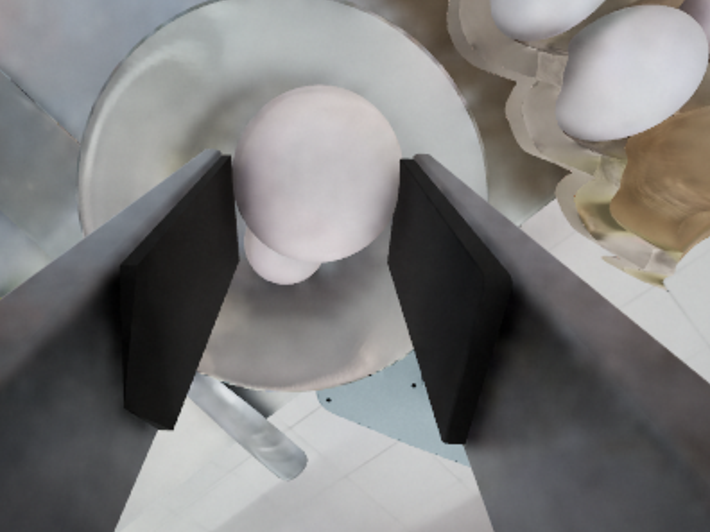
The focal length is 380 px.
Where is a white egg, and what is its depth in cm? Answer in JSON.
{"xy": [321, 160], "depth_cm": 7.5}
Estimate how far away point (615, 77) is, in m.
0.128
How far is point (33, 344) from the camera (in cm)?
3.1
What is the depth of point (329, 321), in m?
0.230
